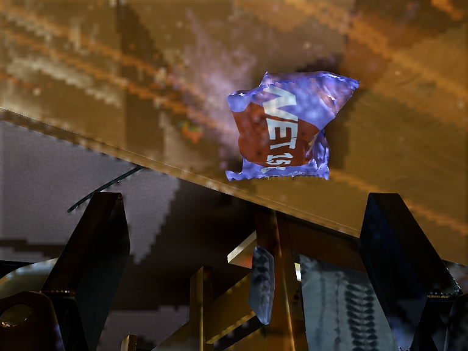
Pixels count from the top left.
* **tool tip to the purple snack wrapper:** 4.0 centimetres
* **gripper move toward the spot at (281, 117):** Right by 1.4 centimetres, then up by 1.2 centimetres, then forward by 3.7 centimetres
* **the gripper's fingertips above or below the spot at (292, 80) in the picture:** Below
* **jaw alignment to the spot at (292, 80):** Right by 1.7 centimetres, then up by 2.6 centimetres
